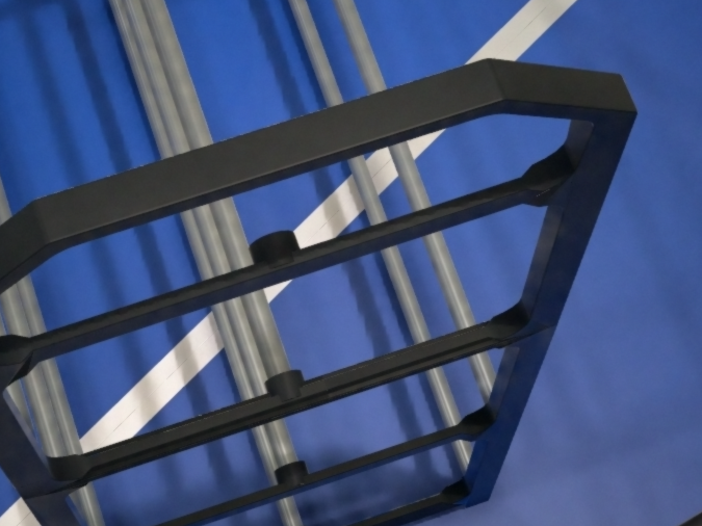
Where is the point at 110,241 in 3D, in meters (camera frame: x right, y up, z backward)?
(-0.118, 0.010, -0.952)

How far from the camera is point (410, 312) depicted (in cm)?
91.9

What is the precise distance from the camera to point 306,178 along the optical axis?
0.963 m

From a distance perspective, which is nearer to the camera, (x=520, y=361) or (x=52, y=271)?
(x=520, y=361)

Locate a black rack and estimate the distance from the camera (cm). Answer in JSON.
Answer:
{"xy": [191, 186], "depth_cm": 43.0}

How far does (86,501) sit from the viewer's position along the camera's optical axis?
2.915 ft

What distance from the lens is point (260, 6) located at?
994 millimetres

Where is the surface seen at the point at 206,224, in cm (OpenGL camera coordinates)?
(-5.9, 1.6, -79.2)

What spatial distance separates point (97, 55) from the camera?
3.231 ft

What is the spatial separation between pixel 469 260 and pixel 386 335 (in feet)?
0.184

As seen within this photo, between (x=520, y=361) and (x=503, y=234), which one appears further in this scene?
(x=503, y=234)

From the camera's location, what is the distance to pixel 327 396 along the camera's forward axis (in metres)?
0.634

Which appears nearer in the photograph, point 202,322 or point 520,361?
point 520,361

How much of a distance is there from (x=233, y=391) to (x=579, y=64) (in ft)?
0.797

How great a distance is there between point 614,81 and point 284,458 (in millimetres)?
322

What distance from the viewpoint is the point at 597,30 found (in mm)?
990

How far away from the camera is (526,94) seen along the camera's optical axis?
446mm

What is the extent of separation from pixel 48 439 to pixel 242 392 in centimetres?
16.0
